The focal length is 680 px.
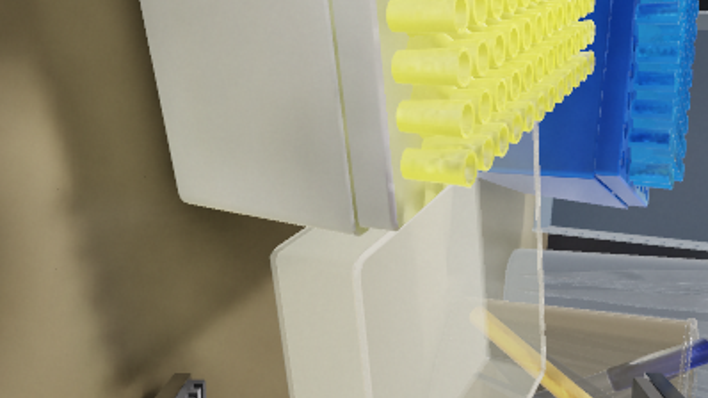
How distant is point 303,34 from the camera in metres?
0.119

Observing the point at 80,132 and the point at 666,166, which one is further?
the point at 666,166

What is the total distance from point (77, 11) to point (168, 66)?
0.020m

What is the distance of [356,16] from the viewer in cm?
11.5

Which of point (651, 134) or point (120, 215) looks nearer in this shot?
point (120, 215)

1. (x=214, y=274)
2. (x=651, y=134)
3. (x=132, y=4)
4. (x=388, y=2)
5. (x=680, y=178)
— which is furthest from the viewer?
(x=680, y=178)

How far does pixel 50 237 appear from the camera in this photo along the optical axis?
0.127 m

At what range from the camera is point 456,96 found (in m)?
0.125

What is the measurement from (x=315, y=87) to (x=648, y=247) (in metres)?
0.337

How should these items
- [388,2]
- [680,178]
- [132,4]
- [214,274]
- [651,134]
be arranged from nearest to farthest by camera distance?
[388,2] → [132,4] → [214,274] → [651,134] → [680,178]

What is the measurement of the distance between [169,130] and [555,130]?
17.5 cm

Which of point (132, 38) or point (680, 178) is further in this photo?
point (680, 178)

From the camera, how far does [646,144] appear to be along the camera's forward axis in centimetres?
27.0

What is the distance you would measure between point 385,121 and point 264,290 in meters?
0.079

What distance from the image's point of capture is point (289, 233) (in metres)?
0.189

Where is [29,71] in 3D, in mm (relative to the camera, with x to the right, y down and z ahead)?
(-56, -22, 120)

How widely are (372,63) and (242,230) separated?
2.81 inches

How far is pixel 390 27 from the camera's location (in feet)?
0.384

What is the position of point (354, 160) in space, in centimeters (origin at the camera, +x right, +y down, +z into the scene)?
(0.0, -0.7, 12.6)

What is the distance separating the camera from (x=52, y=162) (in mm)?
126

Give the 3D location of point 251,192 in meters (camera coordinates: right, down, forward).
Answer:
(-0.021, -0.001, 0.139)

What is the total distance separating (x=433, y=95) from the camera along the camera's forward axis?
4.96 inches

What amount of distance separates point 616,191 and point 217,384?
20.7 centimetres
